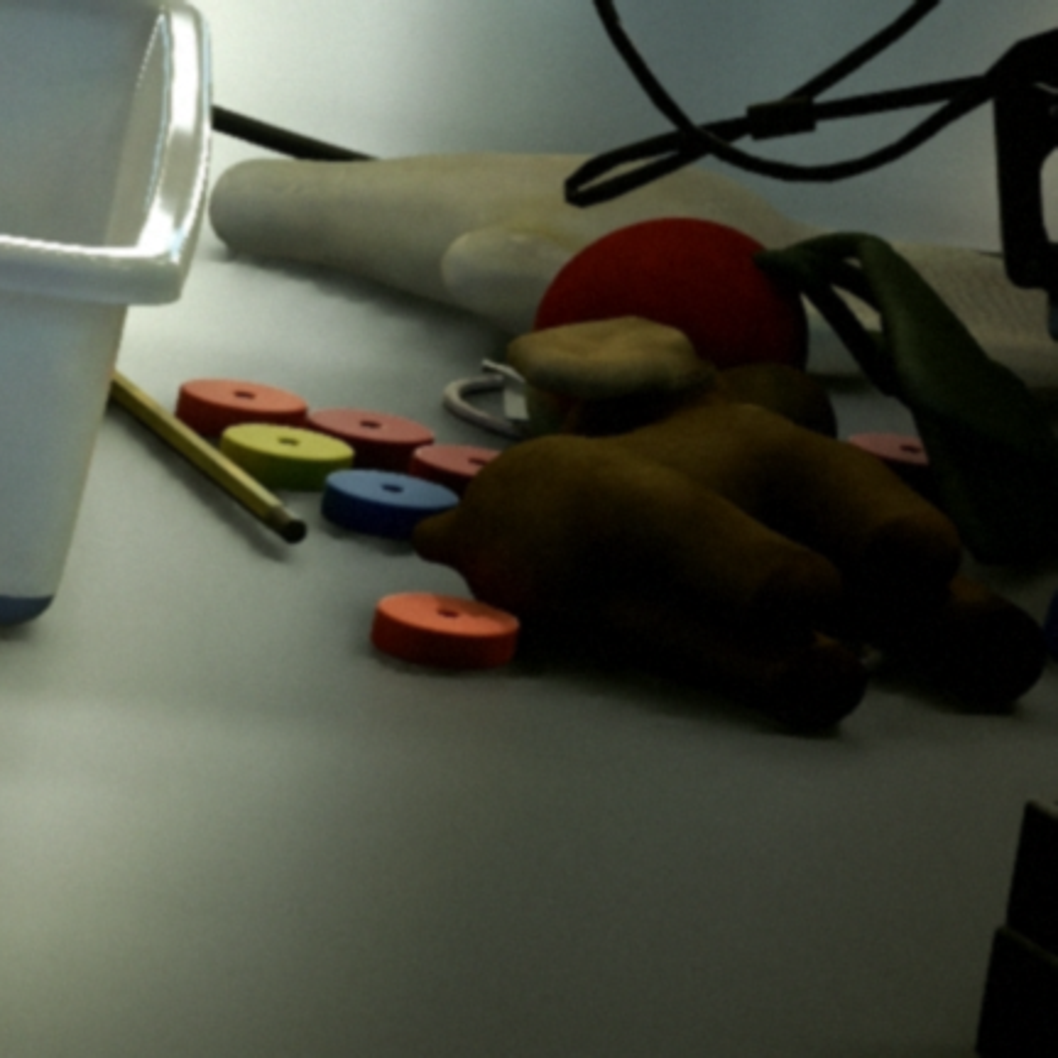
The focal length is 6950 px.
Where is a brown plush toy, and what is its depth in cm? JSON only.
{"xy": [620, 517], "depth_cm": 170.4}
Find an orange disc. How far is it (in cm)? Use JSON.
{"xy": [442, 642], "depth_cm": 169.9}
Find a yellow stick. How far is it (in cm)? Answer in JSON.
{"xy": [219, 468], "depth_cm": 183.2}
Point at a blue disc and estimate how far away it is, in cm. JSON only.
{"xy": [358, 500], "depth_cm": 181.4}
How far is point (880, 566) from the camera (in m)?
1.72
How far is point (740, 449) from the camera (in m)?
1.75
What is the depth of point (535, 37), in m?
2.54
